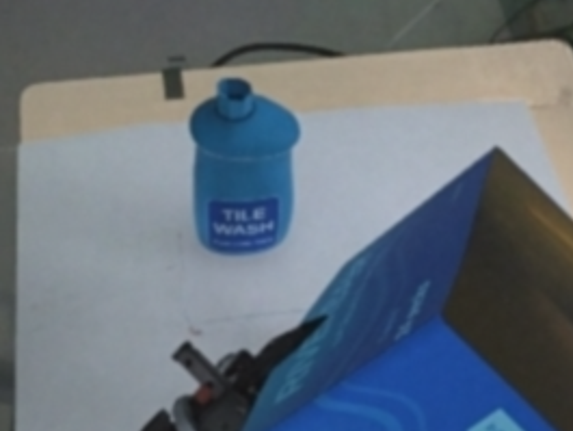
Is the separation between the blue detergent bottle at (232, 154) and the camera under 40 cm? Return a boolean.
false

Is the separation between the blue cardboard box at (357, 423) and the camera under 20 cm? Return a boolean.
false

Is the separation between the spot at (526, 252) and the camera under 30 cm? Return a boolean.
false

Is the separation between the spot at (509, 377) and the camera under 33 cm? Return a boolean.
false

